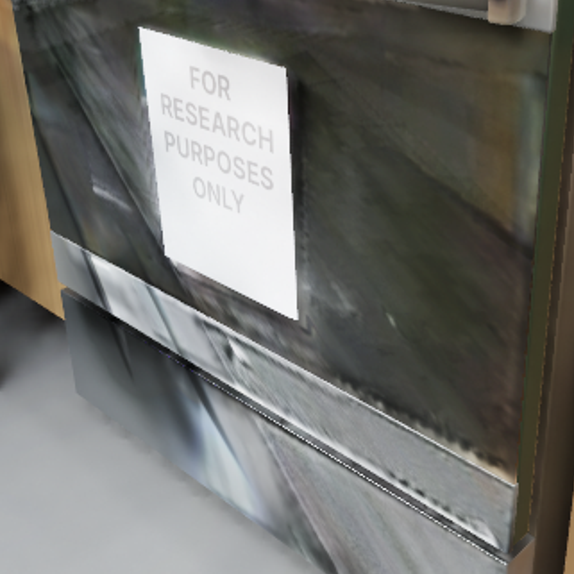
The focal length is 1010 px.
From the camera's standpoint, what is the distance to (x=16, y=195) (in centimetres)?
158.1

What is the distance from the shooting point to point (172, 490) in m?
1.403

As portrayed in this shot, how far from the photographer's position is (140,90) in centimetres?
109.3

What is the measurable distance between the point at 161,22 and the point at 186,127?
0.111 metres

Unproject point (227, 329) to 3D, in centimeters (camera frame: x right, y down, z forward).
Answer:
(-6.7, 4.8, 115.2)

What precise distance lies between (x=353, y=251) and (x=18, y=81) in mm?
718

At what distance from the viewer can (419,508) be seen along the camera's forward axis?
3.368ft

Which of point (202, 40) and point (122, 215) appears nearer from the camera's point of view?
point (202, 40)

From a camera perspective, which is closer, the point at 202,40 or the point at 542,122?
the point at 542,122

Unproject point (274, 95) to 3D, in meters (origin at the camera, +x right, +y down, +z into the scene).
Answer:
(-0.012, -0.180, 0.933)

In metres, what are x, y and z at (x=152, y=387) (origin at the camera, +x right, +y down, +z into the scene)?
(-0.175, 0.130, 1.335)

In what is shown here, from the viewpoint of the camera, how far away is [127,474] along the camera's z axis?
1.435 metres

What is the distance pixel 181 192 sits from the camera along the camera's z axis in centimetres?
110.5

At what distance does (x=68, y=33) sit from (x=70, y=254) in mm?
329

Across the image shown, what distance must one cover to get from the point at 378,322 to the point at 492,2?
1.179 feet

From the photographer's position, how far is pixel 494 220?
805 millimetres

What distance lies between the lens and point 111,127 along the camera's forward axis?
45.89 inches

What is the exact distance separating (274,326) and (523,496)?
314mm

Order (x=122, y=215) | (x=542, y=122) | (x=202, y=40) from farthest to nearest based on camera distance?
(x=122, y=215), (x=202, y=40), (x=542, y=122)

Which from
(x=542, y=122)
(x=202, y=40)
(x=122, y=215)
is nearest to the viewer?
(x=542, y=122)

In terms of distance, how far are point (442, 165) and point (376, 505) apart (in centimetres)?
41.5

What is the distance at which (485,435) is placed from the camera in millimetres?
912
